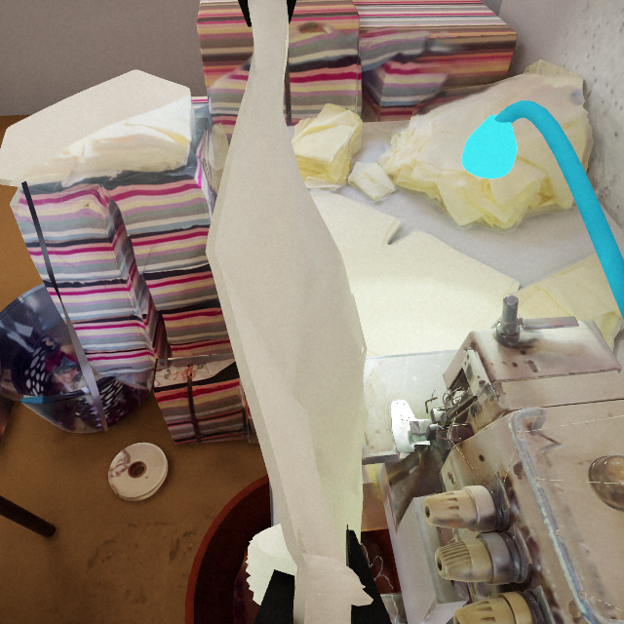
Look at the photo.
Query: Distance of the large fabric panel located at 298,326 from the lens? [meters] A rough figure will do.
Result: It's roughly 0.19 meters from the lens.
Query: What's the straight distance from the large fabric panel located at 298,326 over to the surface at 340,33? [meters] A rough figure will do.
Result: 0.91 meters
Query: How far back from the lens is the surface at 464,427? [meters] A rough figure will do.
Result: 0.34 meters, roughly.
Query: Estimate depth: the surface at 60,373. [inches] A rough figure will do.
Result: 47 inches, roughly.
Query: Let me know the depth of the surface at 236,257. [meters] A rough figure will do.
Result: 0.12 meters, roughly.
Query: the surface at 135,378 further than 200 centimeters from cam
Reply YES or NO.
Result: NO
